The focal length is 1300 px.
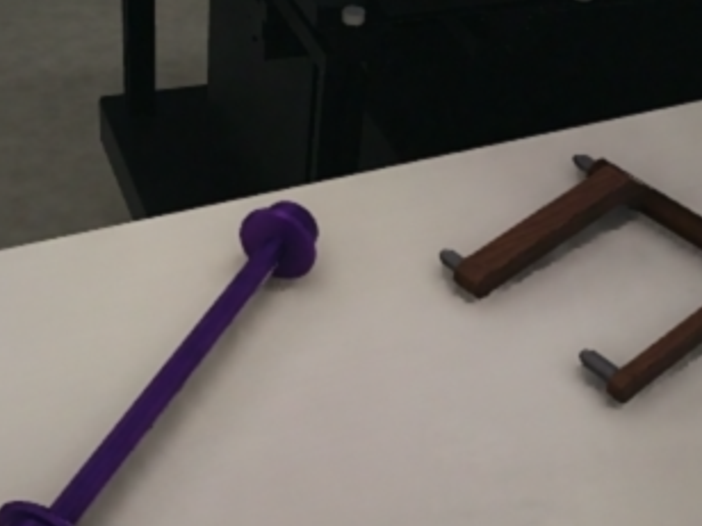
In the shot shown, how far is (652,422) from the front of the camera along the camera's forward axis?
40.3 centimetres

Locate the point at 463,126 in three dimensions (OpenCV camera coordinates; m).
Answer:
(0.083, -0.100, 0.957)

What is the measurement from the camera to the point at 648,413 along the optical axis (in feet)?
1.332

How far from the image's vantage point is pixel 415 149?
3.042ft

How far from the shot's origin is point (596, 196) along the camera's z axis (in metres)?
0.463

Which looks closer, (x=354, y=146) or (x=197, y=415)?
(x=197, y=415)

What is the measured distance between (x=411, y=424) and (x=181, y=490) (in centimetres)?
7.4

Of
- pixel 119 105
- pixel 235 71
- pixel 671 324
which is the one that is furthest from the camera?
pixel 119 105

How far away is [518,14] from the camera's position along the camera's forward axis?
0.585 metres

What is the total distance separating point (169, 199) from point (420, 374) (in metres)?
0.953

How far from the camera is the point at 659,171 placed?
51.7cm

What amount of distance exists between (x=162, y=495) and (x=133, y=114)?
3.709 ft

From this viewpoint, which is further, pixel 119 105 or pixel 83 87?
pixel 83 87

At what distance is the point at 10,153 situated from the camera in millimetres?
1820

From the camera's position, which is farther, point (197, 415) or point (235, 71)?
point (235, 71)

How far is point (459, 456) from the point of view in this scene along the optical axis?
38.4 cm

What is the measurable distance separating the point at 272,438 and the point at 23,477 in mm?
73

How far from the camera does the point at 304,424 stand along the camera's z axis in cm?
38.9

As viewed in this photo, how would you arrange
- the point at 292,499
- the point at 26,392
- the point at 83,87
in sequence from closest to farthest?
the point at 292,499, the point at 26,392, the point at 83,87

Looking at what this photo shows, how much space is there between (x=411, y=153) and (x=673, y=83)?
0.814ft

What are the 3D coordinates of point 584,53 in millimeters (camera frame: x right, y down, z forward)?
(189, -170, 1063)

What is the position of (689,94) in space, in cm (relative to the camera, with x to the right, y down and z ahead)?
(26.3, -13.1, 102.3)

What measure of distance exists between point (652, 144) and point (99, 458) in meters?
0.286
